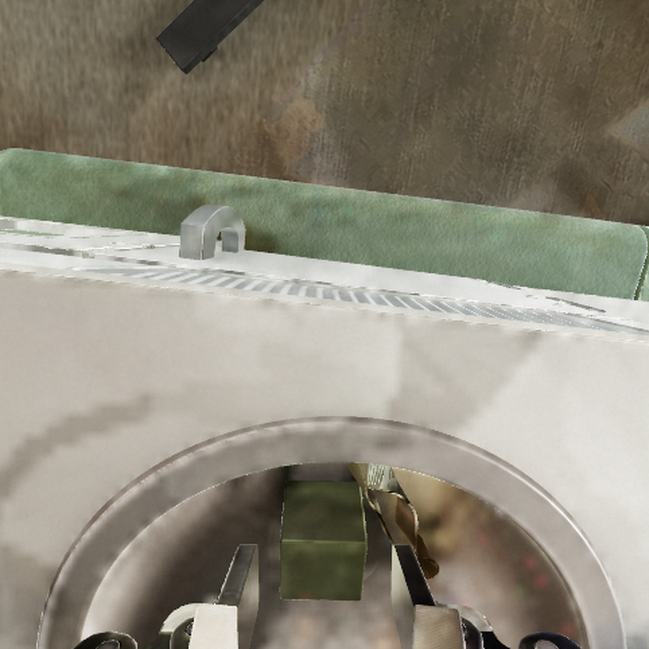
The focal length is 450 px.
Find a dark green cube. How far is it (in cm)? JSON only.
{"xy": [313, 554], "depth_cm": 15.2}
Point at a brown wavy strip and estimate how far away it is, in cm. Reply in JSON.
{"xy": [379, 473], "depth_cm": 15.9}
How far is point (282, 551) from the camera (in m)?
0.151
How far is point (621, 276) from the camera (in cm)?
51.9
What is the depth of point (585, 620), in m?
0.122
